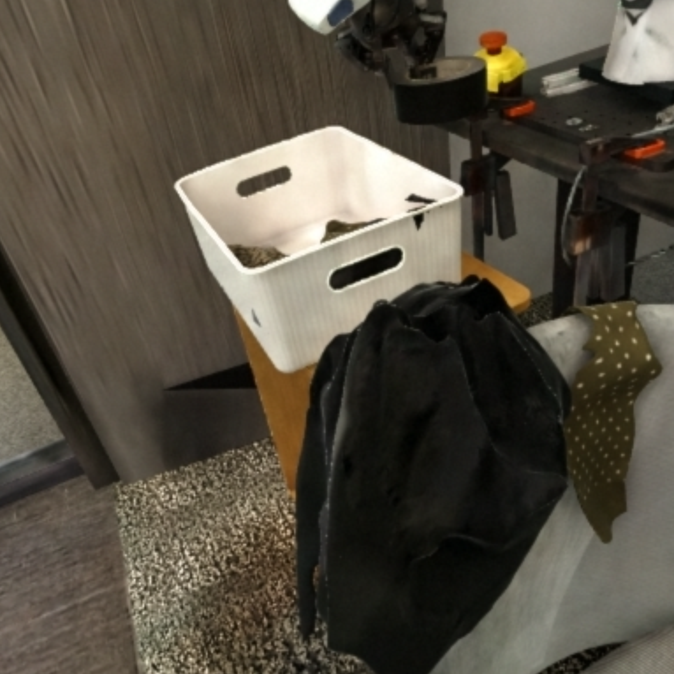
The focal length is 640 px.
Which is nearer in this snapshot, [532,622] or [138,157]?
[532,622]

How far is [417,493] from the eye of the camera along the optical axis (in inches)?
16.79

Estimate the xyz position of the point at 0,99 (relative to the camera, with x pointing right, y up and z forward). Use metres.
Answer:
(-0.576, 0.407, 1.049)

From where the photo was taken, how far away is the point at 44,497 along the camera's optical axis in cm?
161.4

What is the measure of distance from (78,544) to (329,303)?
3.542ft

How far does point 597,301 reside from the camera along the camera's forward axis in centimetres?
98.5

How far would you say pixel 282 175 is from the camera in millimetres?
1291

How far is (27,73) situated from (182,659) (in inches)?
43.96

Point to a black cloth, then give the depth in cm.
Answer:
[453,479], 42.9 cm

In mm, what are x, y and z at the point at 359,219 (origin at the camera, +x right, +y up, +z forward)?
(36, 201, 1100)

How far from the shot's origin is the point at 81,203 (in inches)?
46.68

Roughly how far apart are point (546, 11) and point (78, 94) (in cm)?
106.1

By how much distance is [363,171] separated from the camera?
1018 millimetres

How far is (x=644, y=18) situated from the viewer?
82.3cm

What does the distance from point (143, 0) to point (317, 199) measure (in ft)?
1.437

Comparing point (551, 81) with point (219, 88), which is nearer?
point (551, 81)

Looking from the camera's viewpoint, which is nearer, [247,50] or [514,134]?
[514,134]

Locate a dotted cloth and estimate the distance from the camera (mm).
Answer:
(616,373), 570 mm

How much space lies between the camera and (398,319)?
470mm
